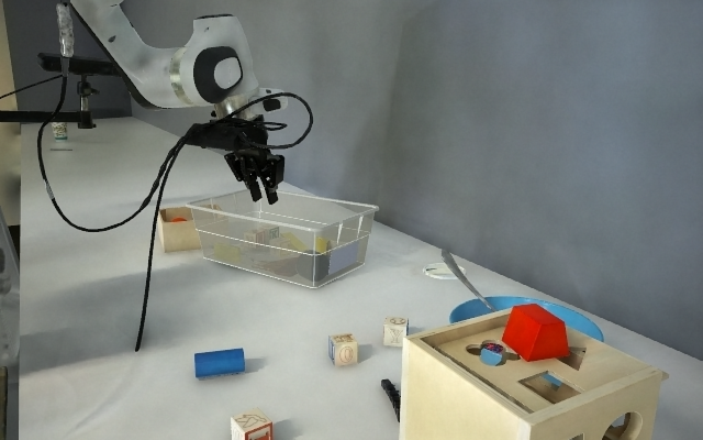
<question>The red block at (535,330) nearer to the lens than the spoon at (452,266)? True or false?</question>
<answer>true</answer>
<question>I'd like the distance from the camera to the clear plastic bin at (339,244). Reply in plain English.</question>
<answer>Somewhere near 96.0 centimetres.</answer>
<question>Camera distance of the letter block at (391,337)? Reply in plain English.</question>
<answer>It's 74.2 centimetres away.</answer>
